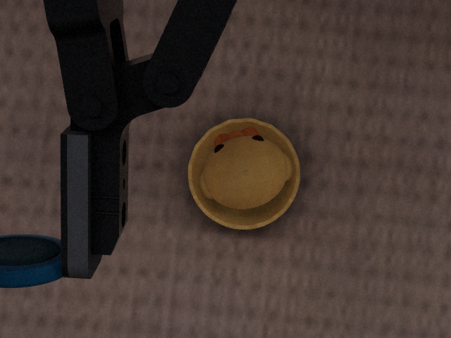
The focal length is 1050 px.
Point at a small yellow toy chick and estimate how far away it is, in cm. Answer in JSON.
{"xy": [246, 156], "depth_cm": 41.7}
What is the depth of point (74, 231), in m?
0.25
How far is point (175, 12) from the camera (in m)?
0.24
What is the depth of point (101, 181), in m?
0.26
